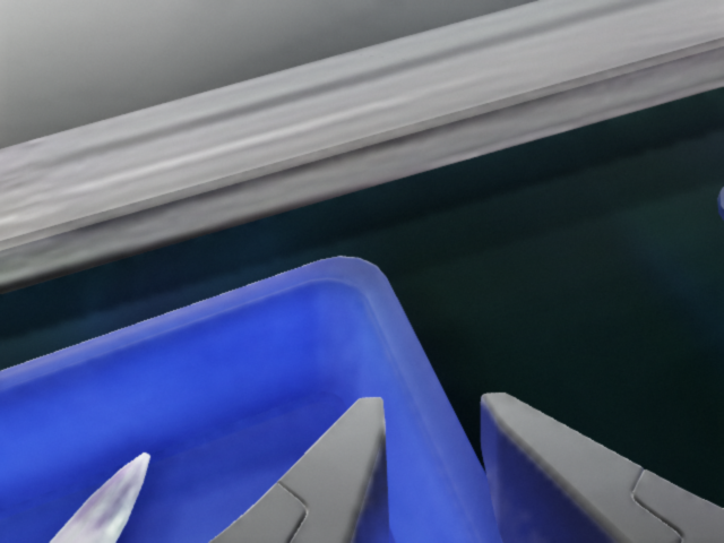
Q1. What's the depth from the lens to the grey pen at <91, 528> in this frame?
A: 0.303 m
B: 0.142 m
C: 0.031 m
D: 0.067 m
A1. B

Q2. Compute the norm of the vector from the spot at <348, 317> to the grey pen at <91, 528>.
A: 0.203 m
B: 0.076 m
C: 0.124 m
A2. B

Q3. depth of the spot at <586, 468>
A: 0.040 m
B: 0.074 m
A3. B

